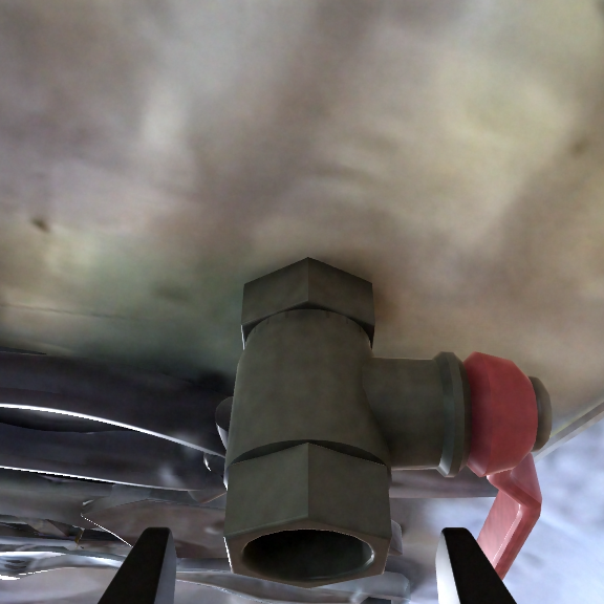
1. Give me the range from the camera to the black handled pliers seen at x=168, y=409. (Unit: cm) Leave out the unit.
16.0
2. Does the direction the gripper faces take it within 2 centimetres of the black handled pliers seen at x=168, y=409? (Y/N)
N
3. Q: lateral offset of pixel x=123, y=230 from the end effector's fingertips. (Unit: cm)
left by 3.3
